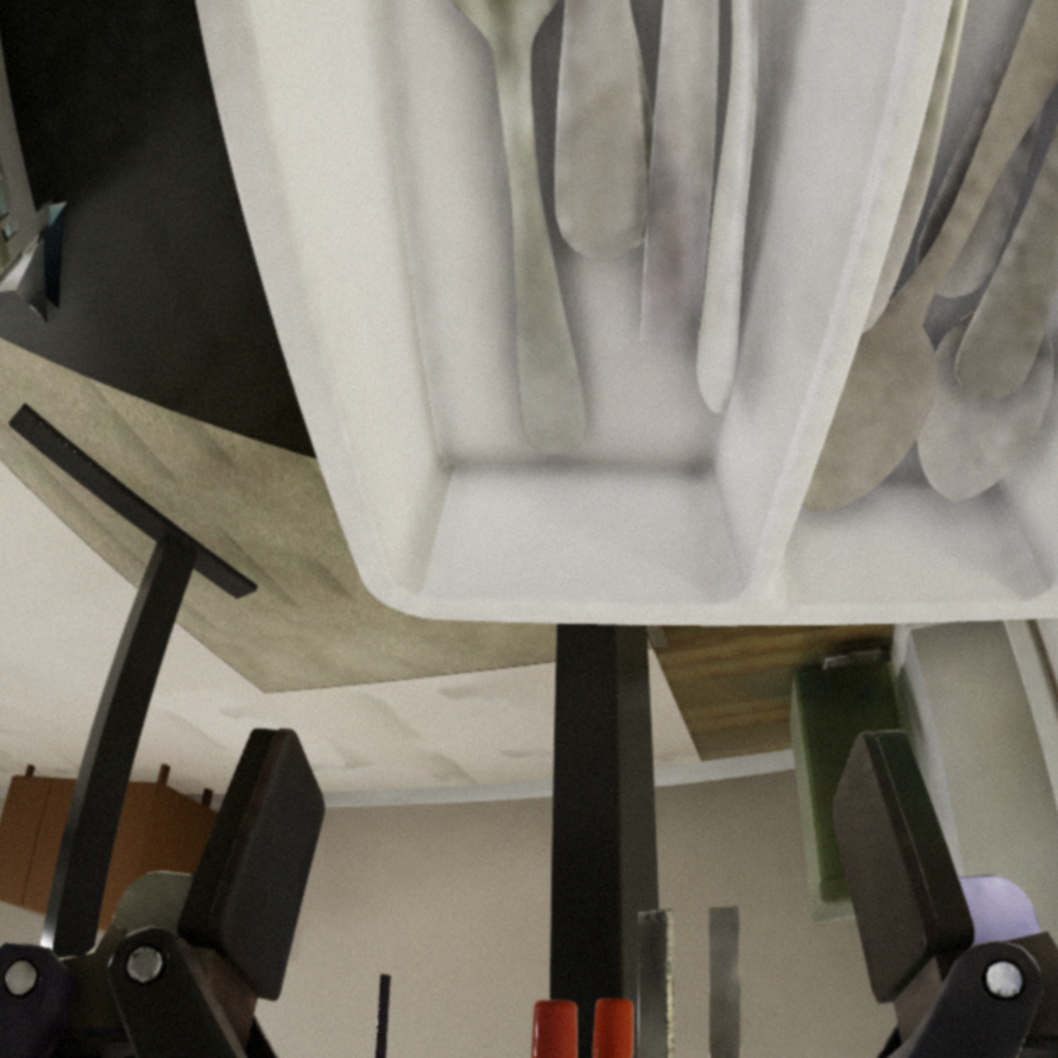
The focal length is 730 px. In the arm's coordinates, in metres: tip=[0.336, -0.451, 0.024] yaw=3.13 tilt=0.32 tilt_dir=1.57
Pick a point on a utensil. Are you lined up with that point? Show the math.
Utensil: at (722, 364)
Going straight down, the gripper lands at: (581, 365)
Error right in the image ≈ 0.031 m
Error up in the image ≈ 0.014 m
Image right, in the arm's axes = (cos(yaw), sin(yaw)) = (cos(3.13), sin(3.13)) = (-1.000, 0.012)
Image up, in the arm's axes = (-sin(yaw), cos(yaw)) = (-0.012, -1.000)
Move = error right · image right + error up · image up = 0.031 · (-1.000, 0.012) + 0.014 · (-0.012, -1.000) = (-0.031, -0.014) m
Target = tip + move = (0.336, -0.451) + (-0.031, -0.014) = (0.305, -0.465) m
Length of the move = √((-0.031)² + (-0.014)²) = 0.034 m
Lined up (within 0.02 m)? 0.034 ≥ 0.02, so no
